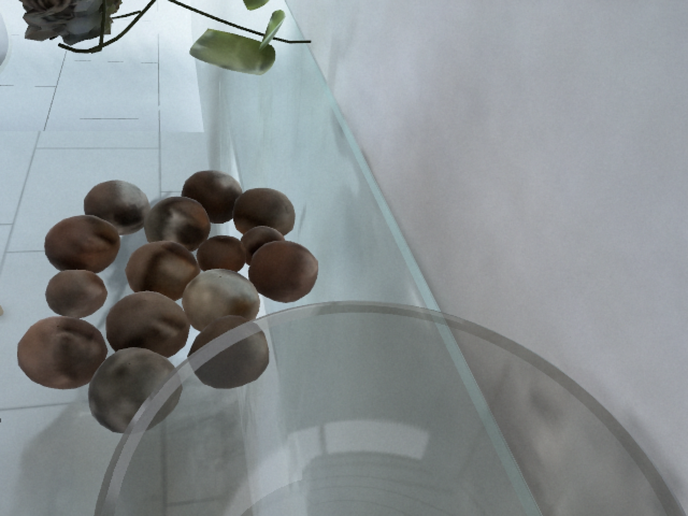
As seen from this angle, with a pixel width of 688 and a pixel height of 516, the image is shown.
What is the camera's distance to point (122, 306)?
0.589 ft

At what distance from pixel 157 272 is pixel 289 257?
0.04 metres

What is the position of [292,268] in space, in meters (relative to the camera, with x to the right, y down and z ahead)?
(-0.017, 0.003, 0.205)

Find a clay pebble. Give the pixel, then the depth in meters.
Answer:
(165, 318), 0.178 meters

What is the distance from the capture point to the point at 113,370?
0.16 metres

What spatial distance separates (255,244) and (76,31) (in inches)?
8.02

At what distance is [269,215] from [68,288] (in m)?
0.07

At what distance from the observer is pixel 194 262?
0.20 metres

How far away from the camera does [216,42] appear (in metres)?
0.38

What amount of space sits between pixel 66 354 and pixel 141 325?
2.0 centimetres

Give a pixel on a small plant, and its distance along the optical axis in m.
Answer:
[89,25], 0.348 m

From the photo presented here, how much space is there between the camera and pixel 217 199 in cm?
23.4

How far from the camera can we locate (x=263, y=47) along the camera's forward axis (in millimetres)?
375

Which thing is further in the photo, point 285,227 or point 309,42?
point 309,42

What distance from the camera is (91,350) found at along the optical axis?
6.68 inches

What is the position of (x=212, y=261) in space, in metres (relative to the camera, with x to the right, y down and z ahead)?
(-0.044, 0.001, 0.213)

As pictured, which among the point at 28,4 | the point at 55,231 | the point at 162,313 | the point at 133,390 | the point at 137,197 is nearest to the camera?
the point at 133,390

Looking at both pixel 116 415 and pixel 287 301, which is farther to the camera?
pixel 287 301

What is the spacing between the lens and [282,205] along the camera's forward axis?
232mm
